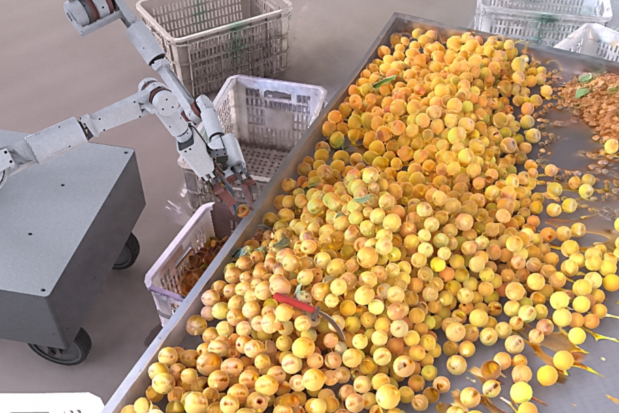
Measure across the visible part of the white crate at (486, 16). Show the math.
Real size ≈ 52.7 cm
Opposite edges: (474, 17), (611, 17)
Size in pixels = 611 − 474 = 137 px
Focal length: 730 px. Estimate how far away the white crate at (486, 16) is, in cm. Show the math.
Depth = focal length × real size ÷ size in pixels = 730 × 52.7 ÷ 137 = 280.8 cm
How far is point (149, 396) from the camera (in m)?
1.444
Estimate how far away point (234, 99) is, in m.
2.536
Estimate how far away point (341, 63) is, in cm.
305.9
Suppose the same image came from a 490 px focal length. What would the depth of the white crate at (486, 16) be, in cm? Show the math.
Depth = focal length × real size ÷ size in pixels = 490 × 52.7 ÷ 137 = 188.5 cm
